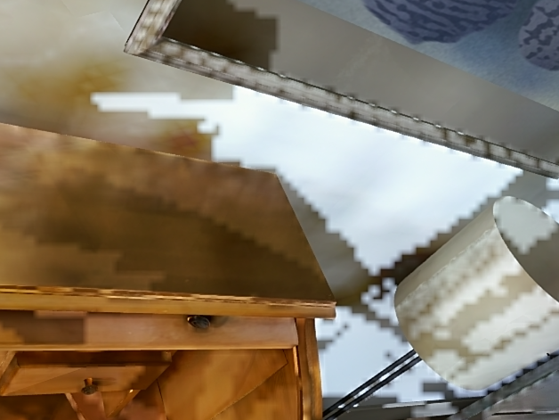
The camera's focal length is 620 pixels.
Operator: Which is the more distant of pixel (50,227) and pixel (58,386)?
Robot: Looks like pixel (58,386).
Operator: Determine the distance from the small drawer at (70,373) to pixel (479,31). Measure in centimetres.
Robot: About 68.3 cm.
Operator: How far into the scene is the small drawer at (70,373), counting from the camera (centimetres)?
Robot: Estimated at 74.6 cm.
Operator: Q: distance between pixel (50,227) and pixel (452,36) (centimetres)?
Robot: My estimate is 56.4 cm.
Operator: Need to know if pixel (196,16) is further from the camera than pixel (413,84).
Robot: no
